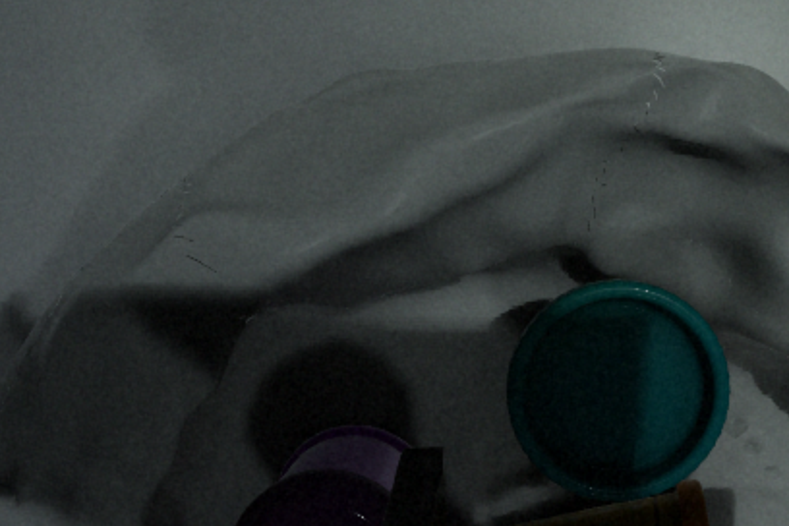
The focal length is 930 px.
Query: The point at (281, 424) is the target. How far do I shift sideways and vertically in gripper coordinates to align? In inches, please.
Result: Left: 3.6 inches / down: 1.0 inches
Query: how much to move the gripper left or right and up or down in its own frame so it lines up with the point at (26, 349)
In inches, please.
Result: Left: 5.2 inches / up: 0.5 inches
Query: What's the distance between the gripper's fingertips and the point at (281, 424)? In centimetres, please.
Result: 12.8 centimetres
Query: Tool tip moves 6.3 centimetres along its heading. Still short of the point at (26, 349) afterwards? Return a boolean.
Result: False
